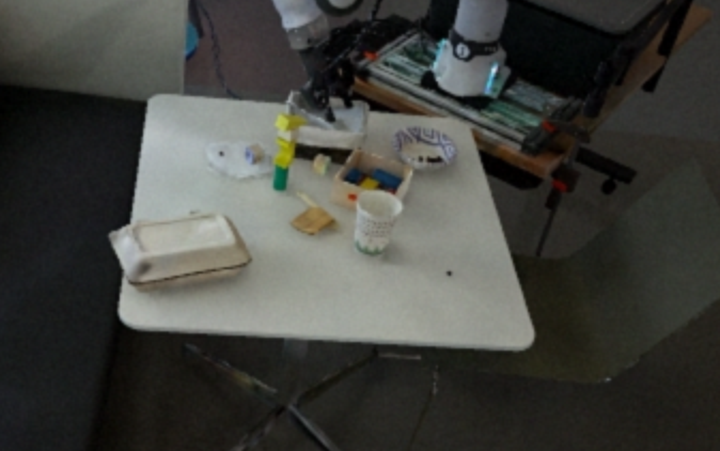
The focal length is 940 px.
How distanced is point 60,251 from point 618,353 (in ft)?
4.15

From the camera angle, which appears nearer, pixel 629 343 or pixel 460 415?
pixel 629 343

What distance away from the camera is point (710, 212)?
2.09 meters

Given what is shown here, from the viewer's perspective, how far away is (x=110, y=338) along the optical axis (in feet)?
6.35

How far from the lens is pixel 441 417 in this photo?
252.6 cm

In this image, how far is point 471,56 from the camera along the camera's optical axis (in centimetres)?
226.9

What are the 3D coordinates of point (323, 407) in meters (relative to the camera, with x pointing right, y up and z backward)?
(-0.097, -0.484, -2.485)

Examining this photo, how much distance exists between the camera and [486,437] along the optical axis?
8.204 ft

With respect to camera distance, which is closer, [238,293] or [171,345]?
[238,293]

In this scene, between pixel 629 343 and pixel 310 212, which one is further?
pixel 629 343

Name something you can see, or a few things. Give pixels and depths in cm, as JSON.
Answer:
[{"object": "wooden box", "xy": [362, 163], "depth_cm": 204.5}, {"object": "beige takeout container", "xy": [165, 261], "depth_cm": 164.3}, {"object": "white napkins", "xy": [233, 157], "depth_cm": 203.5}, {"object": "bowl", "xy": [430, 137], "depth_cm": 218.8}, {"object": "white patterned coffee cup", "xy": [379, 212], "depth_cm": 186.2}]

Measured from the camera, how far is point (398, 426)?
2478 millimetres

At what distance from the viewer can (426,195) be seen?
204.7 cm

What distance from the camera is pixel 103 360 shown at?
6.179 ft

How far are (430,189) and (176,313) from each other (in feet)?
2.22

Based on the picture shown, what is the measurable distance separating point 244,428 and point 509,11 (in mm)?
1261

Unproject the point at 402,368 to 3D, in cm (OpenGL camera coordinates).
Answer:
(12.0, -40.3, -264.2)

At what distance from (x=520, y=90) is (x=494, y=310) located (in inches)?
32.83
